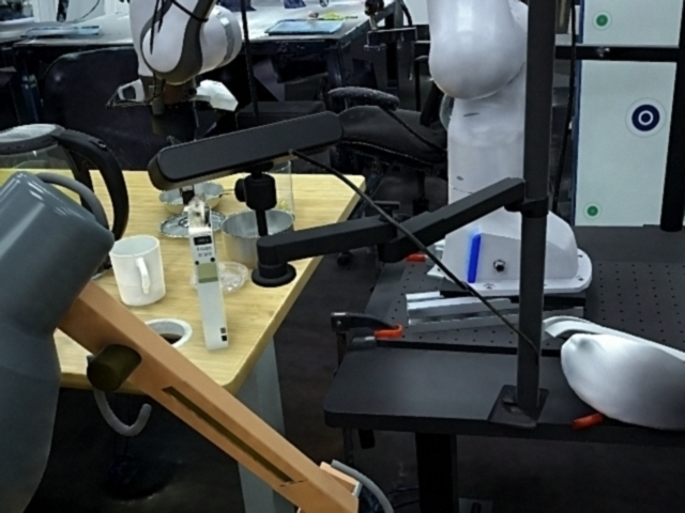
<question>Camera-to-spot at (x=102, y=94) range?</question>
<answer>About 2.12 m.</answer>
<question>distance between the narrow box @ (x=212, y=307) and the desk lamp @ (x=64, y=259)?</question>
<answer>About 0.68 m.</answer>
<question>distance camera the white mug @ (x=141, y=289)</question>
<answer>About 1.16 m.</answer>
<question>What's the depth of the white oval shell @ (x=630, y=368) in this frame?</question>
<answer>About 0.92 m.</answer>
<question>how far between the white mug @ (x=141, y=289) and the white oval shell @ (x=630, y=368)</question>
<answer>About 0.67 m.</answer>
